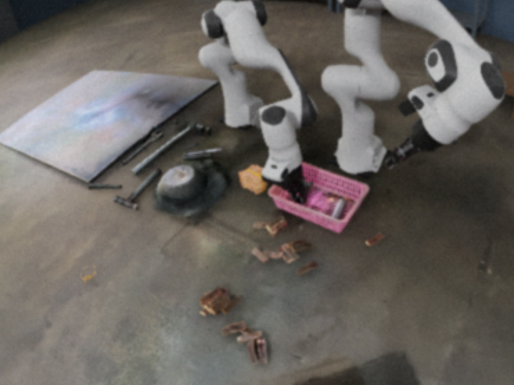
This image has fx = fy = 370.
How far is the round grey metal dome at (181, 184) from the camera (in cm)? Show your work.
True size ≈ 19.6 cm
Endpoints: (158, 196), (205, 173)
Apparent size = √((205 - 158)² + (196 - 173)²) = 52 px
Distance = focal length × true size / apparent size = 370 × 19.6 / 52 = 139.5 cm
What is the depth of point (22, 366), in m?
0.87
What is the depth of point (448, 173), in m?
1.28
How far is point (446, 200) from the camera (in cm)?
118.6
